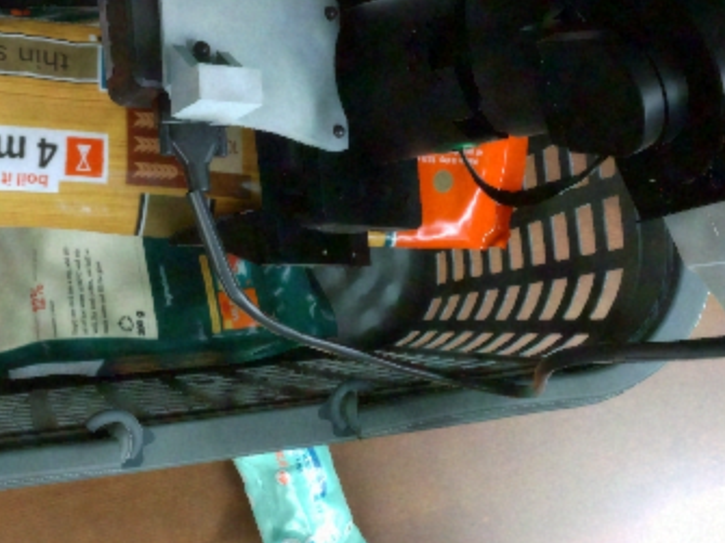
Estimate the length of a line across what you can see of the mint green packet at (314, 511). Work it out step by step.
Actual span: about 5.7 cm
Endpoints: (257, 527), (346, 503)
Span in the image = sqrt((346 - 257)^2 + (527 - 503)^2) = 92 px
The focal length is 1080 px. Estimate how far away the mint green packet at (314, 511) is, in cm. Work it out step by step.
Depth = focal length * actual span / span in the image = 1080 * 5.7 / 92 = 66.9 cm
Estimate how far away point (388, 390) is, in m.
0.451
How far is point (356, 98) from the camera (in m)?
0.367
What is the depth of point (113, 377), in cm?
63.4
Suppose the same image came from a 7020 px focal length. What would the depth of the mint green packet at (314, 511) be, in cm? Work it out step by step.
Depth = focal length * actual span / span in the image = 7020 * 5.7 / 92 = 434.9 cm
